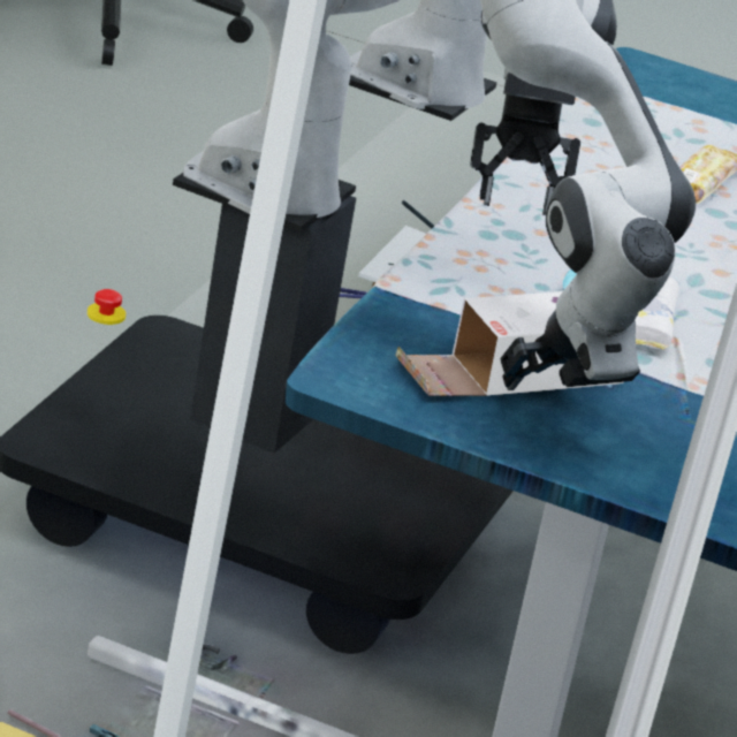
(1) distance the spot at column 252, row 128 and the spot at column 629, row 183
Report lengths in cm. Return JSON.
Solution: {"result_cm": 72}
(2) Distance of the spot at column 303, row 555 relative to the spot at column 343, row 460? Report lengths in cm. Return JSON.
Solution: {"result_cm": 29}
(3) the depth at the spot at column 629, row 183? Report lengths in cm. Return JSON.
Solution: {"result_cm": 311}
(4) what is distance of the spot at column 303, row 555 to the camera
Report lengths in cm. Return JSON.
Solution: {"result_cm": 395}
